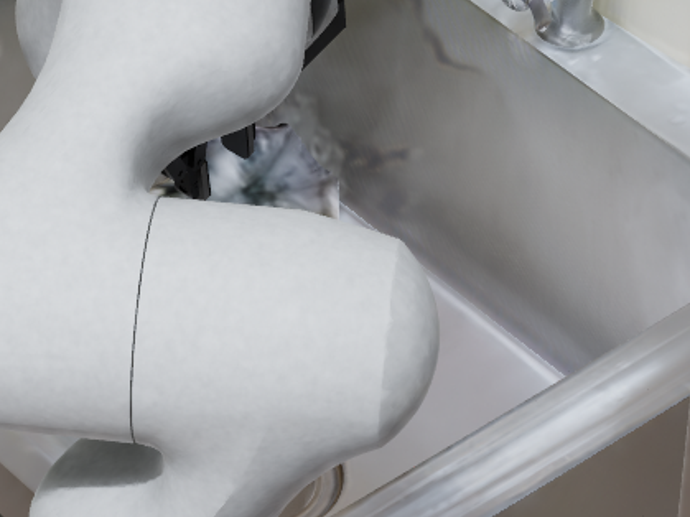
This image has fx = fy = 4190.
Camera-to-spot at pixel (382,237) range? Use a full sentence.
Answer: The camera depth at the spot at pixel (382,237) is 1.84 m.
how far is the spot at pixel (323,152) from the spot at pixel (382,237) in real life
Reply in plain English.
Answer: Straight-line distance, the spot at pixel (382,237) to the spot at pixel (323,152): 0.94 m.
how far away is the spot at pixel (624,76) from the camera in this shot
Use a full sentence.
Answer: The spot at pixel (624,76) lies at roughly 2.53 m from the camera.
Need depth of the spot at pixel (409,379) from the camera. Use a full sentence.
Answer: In camera coordinates, the spot at pixel (409,379) has a depth of 1.82 m.
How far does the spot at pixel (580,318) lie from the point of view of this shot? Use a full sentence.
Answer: The spot at pixel (580,318) sits 2.63 m from the camera.
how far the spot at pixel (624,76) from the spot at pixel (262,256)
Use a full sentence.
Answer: The 3D distance between the spot at pixel (624,76) and the spot at pixel (262,256) comes to 0.75 m.
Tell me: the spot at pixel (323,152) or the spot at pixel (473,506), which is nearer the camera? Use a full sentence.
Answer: In this photo, of the spot at pixel (323,152) and the spot at pixel (473,506), the one closer to the camera is the spot at pixel (473,506).
